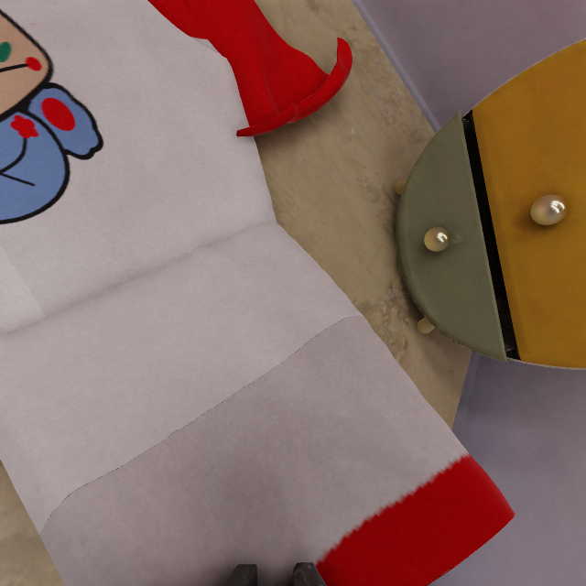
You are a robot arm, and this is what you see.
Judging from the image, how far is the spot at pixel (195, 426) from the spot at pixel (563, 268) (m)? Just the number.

0.270

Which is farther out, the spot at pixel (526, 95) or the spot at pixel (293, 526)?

spot at pixel (526, 95)

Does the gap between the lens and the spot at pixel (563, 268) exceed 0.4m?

no

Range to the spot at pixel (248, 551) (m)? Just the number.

0.088

